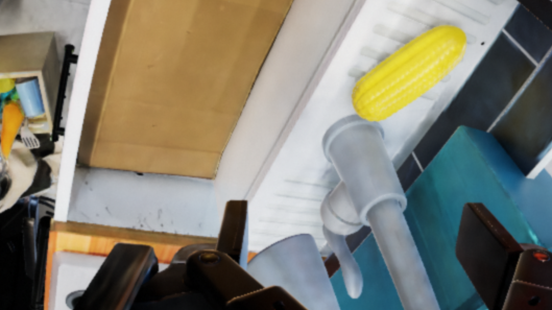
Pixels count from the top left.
Is the target, the yellow corn at [393, 79], left or right of where the fingers are?
Answer:
right
distance camera the yellow corn at [393, 79]
(in millimeters)
Answer:
approximately 303 mm
Given the wrist camera frame, should the end effector be moved up or down to point directly at the yellow corn at [393, 79]?
Answer:
up
